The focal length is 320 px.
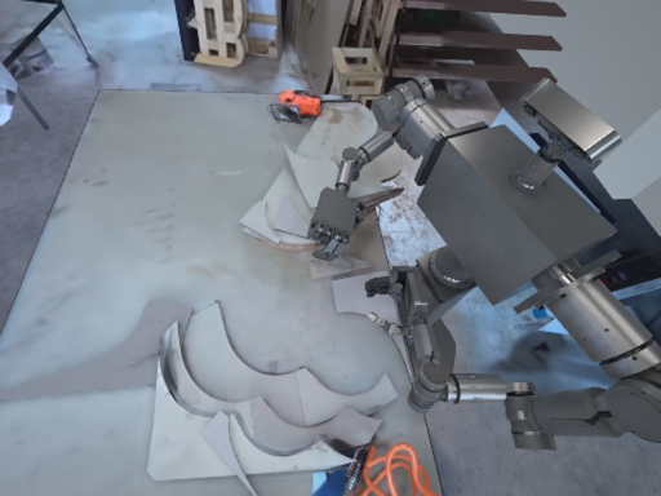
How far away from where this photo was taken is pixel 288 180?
1292 millimetres

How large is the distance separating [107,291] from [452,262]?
105.2 centimetres

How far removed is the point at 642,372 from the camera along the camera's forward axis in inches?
21.52

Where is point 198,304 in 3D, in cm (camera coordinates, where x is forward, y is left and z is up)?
(103.6, 42.3, -18.0)

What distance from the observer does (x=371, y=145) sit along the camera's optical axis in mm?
1132

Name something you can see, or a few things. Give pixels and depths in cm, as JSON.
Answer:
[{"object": "scalloped silver-grey strip", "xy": [264, 438], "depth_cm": 84.4}, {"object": "flat whitish panel", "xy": [178, 428], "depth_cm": 83.6}, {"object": "wavy pale grey cutout", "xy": [207, 371], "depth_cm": 92.6}]

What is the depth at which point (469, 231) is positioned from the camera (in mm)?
730

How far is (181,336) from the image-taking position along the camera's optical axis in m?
0.961

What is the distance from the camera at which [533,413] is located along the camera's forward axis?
0.690 m

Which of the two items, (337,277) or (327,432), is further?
(337,277)

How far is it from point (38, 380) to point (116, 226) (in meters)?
0.518

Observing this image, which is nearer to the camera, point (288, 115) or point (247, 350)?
point (247, 350)

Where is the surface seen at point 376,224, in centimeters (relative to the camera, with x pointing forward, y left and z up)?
(127.6, -18.0, 9.4)

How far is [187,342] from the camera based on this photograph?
3.155ft

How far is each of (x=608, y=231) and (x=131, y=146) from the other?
5.273 feet

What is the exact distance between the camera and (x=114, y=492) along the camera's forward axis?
0.774 meters

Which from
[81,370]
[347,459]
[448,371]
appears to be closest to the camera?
[347,459]

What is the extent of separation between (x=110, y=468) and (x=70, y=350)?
34.6 centimetres
